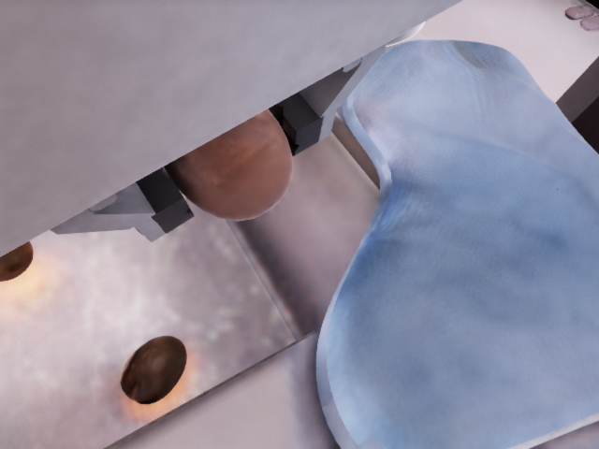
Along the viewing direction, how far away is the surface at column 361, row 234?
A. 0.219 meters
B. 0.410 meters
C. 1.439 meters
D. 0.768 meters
A
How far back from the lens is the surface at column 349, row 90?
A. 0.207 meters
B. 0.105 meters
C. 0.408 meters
B
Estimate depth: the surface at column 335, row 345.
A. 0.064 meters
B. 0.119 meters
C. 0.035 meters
B
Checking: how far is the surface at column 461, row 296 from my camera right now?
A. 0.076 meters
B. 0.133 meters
B
